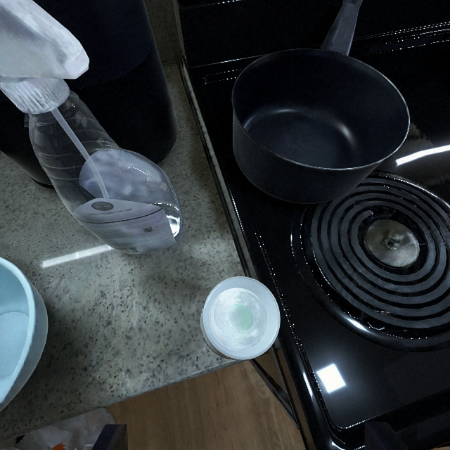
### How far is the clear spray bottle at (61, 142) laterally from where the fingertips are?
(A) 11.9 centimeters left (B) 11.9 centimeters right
A

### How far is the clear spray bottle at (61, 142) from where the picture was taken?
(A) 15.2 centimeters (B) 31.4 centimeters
A

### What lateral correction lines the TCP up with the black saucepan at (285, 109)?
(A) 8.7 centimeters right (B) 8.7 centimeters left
A

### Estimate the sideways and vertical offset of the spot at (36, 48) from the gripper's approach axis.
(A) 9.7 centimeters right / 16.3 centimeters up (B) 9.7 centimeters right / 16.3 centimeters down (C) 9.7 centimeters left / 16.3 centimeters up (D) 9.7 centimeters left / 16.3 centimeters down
C

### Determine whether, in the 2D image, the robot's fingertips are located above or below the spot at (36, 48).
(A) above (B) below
B

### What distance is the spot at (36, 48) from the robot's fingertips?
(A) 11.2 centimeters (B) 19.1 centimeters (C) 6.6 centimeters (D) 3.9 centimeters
B

